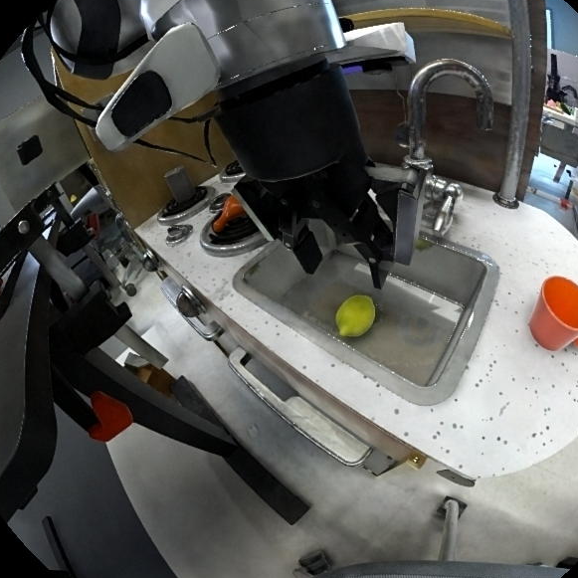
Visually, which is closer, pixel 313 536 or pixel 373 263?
pixel 373 263

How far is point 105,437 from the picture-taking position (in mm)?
215

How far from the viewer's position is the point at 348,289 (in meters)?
0.337

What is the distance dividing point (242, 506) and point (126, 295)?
125.8 centimetres

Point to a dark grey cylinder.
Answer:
(184, 186)

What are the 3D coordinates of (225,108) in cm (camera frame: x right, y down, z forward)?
(-3.3, -8.9, 10.8)

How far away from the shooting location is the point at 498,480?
1.313 ft

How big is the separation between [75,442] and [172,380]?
63.4cm

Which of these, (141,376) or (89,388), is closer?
(89,388)

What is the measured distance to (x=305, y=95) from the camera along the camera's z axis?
91 millimetres

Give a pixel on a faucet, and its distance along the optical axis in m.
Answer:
(437, 70), 0.165 m

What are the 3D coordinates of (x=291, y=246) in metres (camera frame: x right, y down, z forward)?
(0.002, -0.035, 0.215)

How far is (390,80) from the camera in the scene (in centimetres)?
28.3

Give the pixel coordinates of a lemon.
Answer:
(352, 315)

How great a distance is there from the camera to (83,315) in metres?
0.173

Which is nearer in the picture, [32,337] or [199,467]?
[32,337]

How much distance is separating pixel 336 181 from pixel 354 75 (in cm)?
33.5

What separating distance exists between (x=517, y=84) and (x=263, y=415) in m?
0.910

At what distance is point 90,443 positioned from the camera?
0.746 m

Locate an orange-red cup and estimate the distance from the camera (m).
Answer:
[565, 321], 0.142 m

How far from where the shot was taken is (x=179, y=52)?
0.067 meters
